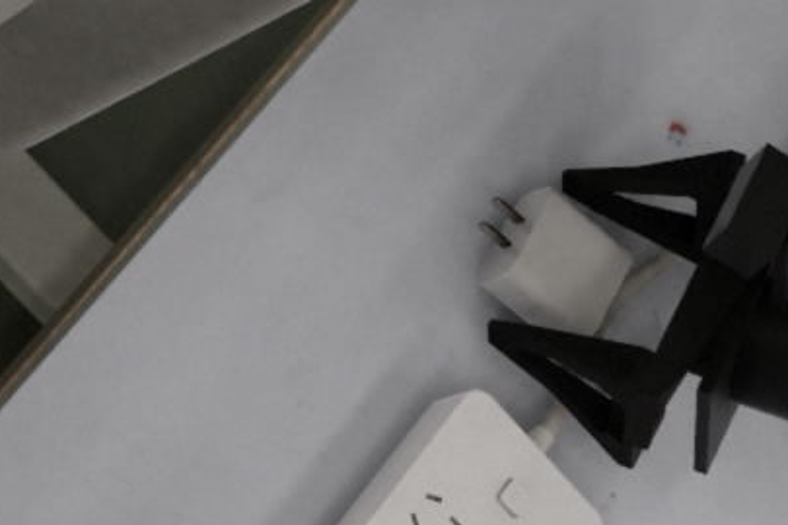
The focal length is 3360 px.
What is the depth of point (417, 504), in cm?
132.9
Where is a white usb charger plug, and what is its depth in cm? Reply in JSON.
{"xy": [539, 247], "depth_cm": 138.3}
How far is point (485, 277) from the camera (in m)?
1.389
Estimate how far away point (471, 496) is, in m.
1.344
